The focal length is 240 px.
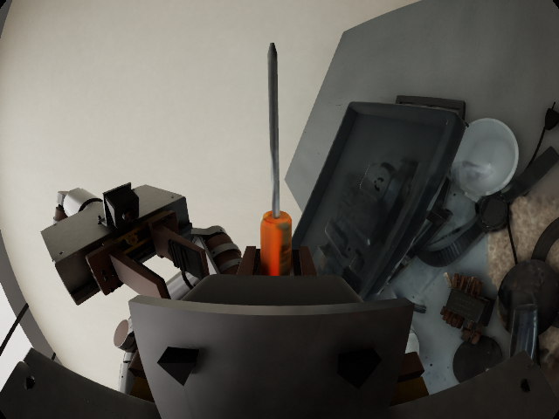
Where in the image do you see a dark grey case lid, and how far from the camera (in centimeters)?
(390,171), 36.5 centimeters

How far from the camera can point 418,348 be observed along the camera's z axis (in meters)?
0.268

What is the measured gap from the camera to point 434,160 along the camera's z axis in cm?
25.2

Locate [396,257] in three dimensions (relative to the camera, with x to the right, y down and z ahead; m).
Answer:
(0.161, 0.067, 0.295)

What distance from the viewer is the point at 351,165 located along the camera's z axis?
0.489 metres

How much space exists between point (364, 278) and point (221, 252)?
10.57 inches

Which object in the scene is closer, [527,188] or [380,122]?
[527,188]

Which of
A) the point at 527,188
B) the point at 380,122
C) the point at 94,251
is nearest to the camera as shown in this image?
the point at 94,251

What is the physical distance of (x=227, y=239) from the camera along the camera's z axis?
18.89 inches

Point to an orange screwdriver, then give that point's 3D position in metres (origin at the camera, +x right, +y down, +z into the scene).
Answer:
(278,241), at (0.000, 0.012, 0.086)

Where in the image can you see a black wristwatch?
[496,205]

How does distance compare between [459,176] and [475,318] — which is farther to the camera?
[459,176]

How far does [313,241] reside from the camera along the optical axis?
1.864 ft

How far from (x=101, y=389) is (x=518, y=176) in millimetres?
384

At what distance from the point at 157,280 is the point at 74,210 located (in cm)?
19.0

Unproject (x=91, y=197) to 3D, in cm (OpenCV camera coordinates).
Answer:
(-22.1, -1.4, 21.8)

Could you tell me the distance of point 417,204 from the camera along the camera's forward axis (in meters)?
0.269

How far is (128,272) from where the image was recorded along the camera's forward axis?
13.9 centimetres

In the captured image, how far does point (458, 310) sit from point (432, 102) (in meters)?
0.355

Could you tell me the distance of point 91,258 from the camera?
0.132 metres
